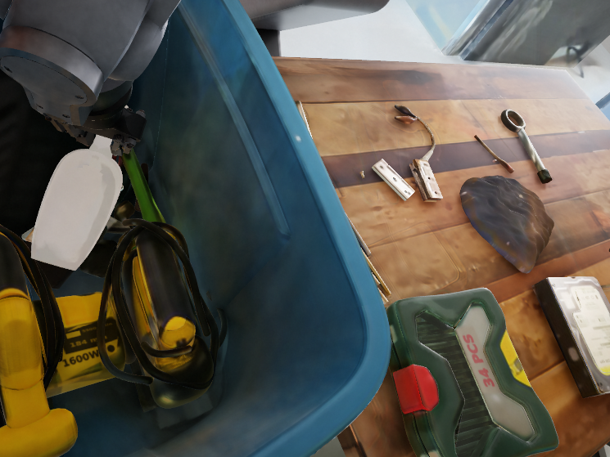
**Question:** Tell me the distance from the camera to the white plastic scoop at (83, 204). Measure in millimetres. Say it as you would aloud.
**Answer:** five hundred twenty-nine millimetres

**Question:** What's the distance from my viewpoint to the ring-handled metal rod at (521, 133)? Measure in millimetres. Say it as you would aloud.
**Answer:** eight hundred two millimetres

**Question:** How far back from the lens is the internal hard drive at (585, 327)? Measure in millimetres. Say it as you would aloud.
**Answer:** five hundred seventy-three millimetres

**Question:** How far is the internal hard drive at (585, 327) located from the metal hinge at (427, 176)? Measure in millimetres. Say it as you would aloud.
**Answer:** two hundred seventy-eight millimetres

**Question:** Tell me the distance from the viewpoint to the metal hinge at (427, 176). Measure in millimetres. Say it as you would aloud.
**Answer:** six hundred twenty-eight millimetres

